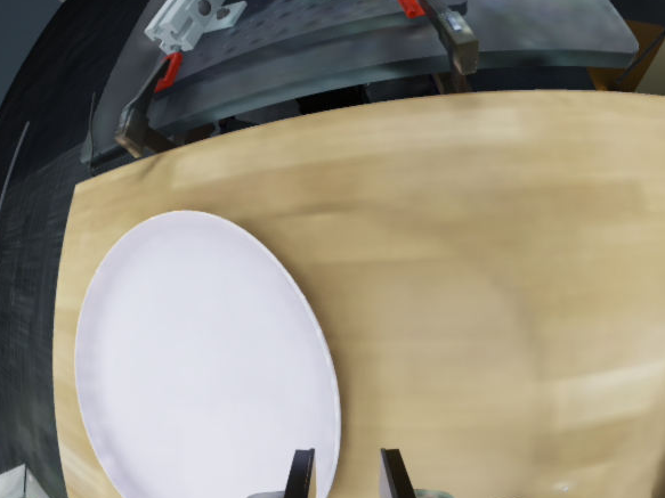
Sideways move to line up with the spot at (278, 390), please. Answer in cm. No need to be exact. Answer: Probably 4 cm to the left.
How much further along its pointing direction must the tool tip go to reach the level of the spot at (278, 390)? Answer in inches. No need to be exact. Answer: 3 in more.
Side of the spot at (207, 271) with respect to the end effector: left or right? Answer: Should be left.
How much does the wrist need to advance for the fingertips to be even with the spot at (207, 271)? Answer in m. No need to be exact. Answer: 0.10 m or so.
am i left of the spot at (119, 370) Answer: nope
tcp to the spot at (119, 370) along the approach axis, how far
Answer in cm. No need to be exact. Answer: Around 12 cm forward.
